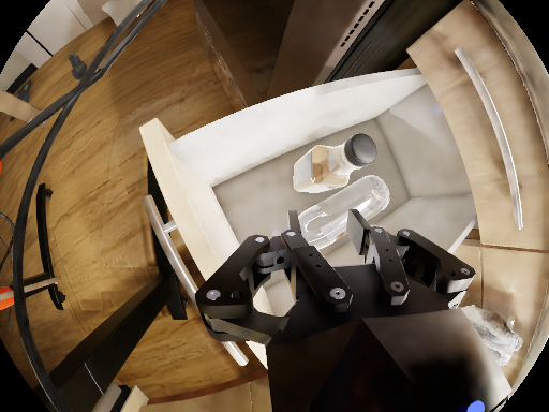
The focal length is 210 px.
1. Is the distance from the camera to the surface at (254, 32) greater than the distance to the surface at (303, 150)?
No.
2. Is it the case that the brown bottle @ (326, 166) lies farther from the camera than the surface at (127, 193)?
No.
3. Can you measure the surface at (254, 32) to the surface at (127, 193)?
0.792 metres
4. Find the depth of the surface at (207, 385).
It's about 0.767 metres away.
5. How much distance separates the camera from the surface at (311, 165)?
The surface at (311, 165) sits about 0.314 metres away.
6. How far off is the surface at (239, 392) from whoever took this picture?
Estimated at 0.663 metres.
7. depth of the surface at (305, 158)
Close to 0.347 metres.
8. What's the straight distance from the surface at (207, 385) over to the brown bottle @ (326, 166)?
1.177 metres
